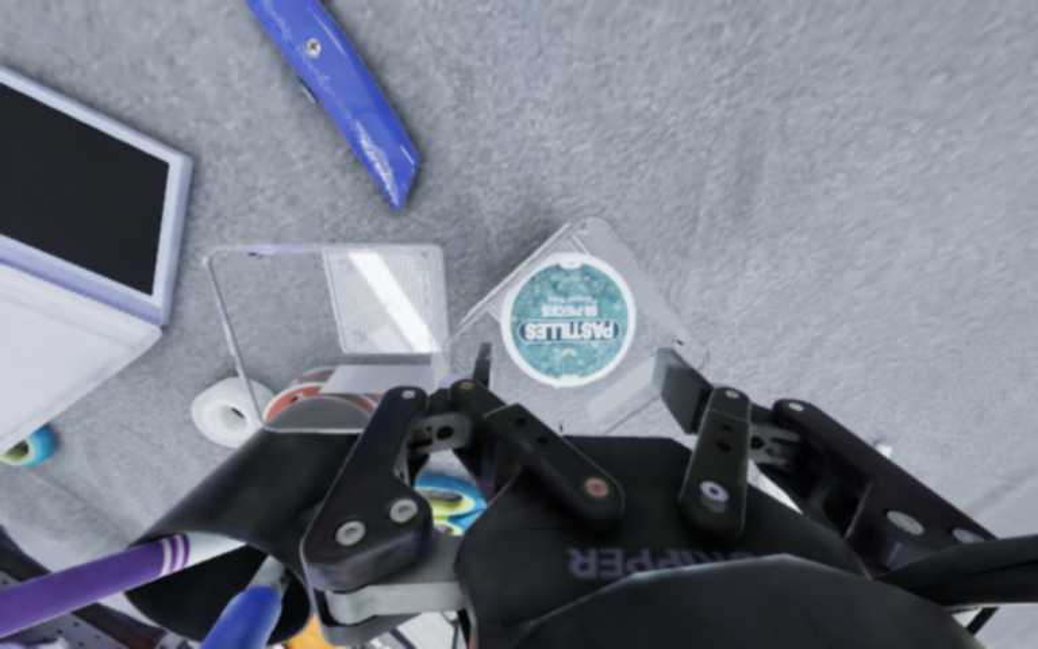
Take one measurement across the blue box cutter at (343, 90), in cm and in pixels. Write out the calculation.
Physical size ~ 3.1 cm
Edges: (323, 104), (370, 73)
Apparent size = sqrt((370 - 323)**2 + (104 - 73)**2) = 56 px
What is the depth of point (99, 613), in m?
0.357
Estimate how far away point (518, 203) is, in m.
0.215
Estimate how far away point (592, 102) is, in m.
0.195
